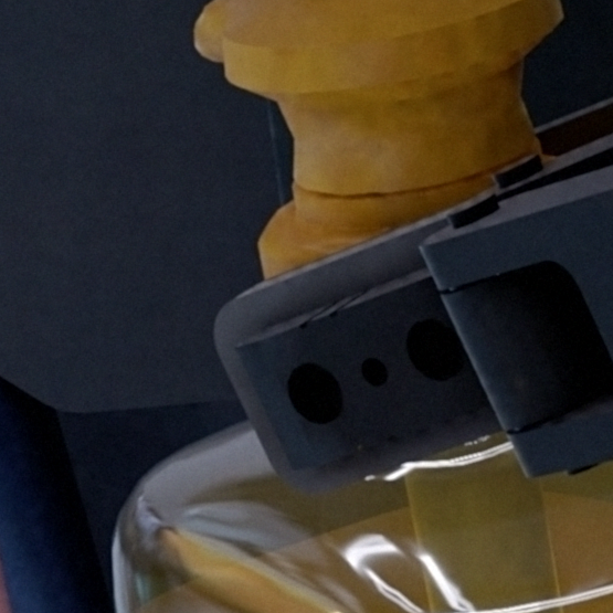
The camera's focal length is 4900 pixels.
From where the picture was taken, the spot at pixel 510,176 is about 47.3 centimeters away.
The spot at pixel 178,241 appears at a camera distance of 66.5 centimeters.
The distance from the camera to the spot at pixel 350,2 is 50.2 centimeters.
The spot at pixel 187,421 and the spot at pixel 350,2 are 51.3 centimeters apart.
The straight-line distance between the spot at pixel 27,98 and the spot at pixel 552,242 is 22.7 centimeters.
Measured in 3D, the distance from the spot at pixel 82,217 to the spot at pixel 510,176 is 19.7 centimeters.
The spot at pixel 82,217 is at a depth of 66.3 centimeters.
